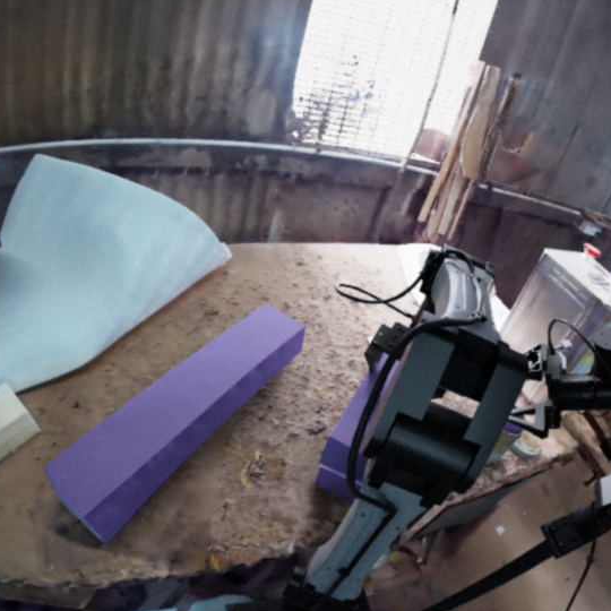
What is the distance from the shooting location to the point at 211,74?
1255 mm

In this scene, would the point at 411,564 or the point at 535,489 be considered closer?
the point at 411,564

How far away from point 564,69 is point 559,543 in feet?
6.833

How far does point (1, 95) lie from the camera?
3.343ft

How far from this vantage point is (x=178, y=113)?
4.297 ft

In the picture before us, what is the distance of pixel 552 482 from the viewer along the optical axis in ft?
6.161

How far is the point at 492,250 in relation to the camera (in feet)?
7.468

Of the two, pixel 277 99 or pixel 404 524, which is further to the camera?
pixel 277 99

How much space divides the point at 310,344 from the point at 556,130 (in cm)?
189.2

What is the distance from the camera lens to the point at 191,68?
1221 millimetres

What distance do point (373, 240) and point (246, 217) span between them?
64.5cm

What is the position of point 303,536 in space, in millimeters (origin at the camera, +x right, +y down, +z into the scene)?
(-4, 360, 575)

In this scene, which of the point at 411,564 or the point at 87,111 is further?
the point at 411,564

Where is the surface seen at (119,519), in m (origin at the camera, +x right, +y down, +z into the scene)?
(-0.256, 0.283, 0.466)

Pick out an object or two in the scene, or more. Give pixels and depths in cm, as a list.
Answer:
- long purple foam strip (134, 446): 51.7 cm
- wooden planks (476, 140): 151.2 cm

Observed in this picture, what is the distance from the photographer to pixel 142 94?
122.1 centimetres

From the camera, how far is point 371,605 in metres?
1.256

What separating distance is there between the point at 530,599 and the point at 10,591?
6.417 feet
